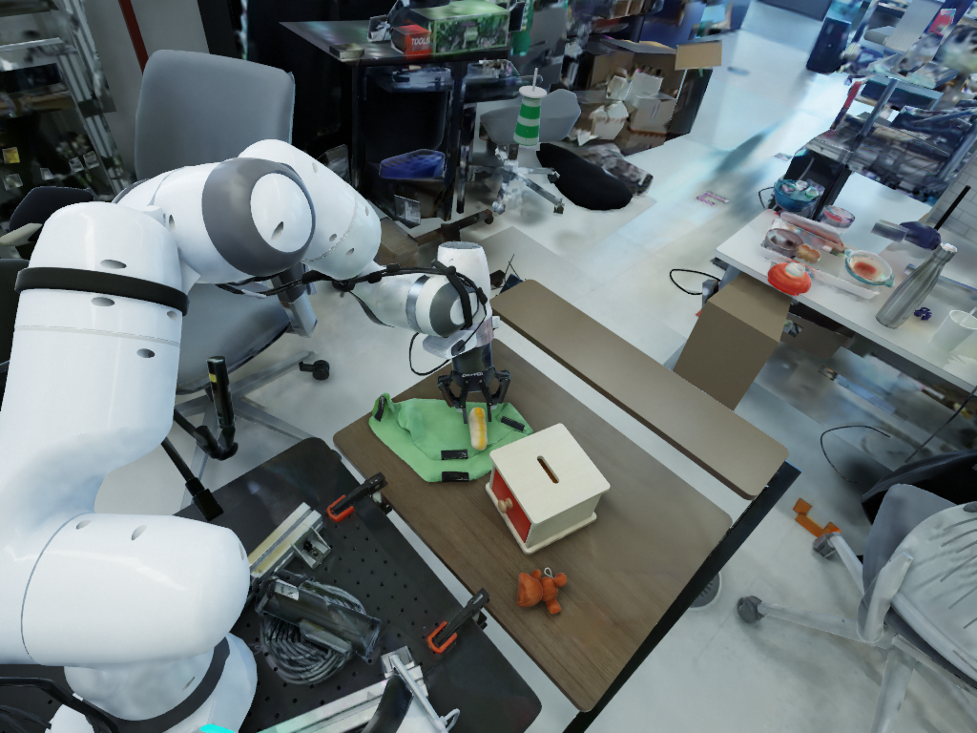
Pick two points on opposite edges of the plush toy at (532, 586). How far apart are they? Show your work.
Actual size ≈ 6.5 cm
Edge pixels: (518, 584), (558, 592)
Size in the image = √((558 - 518)² + (592 - 584)²) = 41 px
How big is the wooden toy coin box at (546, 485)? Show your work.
Actual size ≈ 18.6 cm
Edge pixels: (519, 440), (574, 531)
Size in the image = √((574 - 519)² + (531 - 440)²) = 106 px
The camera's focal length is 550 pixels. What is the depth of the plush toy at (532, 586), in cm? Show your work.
Distance from the camera = focal length · actual size / size in the image = 550 · 6.5 / 41 = 87.2 cm
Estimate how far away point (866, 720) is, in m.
1.43
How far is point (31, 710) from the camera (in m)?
0.68
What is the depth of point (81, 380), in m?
0.39
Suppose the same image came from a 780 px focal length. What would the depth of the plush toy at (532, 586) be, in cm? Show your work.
Distance from the camera = focal length · actual size / size in the image = 780 · 6.5 / 41 = 123.7 cm
